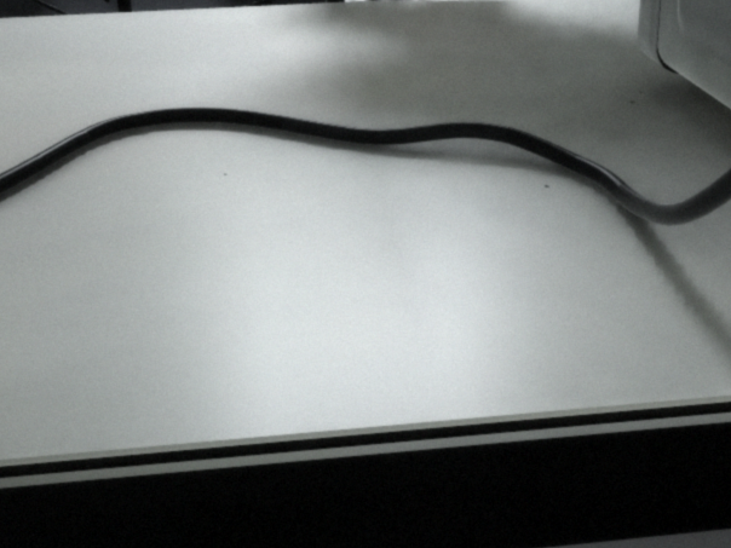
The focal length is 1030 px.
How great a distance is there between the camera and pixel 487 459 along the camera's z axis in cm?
24.7

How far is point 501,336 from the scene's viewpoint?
0.29 metres

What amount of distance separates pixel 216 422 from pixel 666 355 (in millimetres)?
122

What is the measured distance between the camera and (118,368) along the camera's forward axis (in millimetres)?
285

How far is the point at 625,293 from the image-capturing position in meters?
0.31

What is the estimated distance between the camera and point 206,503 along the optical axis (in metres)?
0.24

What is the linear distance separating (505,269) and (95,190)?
176 millimetres

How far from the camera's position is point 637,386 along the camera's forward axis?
26.5 cm

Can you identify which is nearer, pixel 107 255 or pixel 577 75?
pixel 107 255

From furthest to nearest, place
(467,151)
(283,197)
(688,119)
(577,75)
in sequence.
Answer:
1. (577,75)
2. (688,119)
3. (467,151)
4. (283,197)

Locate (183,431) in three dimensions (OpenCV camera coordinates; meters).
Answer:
(-0.045, 0.039, 0.255)

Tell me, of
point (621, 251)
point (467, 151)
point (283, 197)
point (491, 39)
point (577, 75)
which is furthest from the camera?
point (491, 39)

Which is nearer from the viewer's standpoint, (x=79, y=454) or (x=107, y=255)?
(x=79, y=454)

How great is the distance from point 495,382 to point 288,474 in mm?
61

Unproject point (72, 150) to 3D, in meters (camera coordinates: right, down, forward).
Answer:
(-0.128, -0.054, 0.452)

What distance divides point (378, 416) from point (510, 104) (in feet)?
0.93

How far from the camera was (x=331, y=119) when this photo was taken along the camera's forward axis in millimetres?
493

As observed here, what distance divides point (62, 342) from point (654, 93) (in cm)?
33.5

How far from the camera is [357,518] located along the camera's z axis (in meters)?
0.25

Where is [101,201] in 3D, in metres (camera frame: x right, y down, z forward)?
(-0.102, -0.028, 0.403)

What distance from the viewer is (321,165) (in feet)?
1.42

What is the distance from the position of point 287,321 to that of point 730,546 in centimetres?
14.2

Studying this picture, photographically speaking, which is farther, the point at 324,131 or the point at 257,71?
the point at 257,71
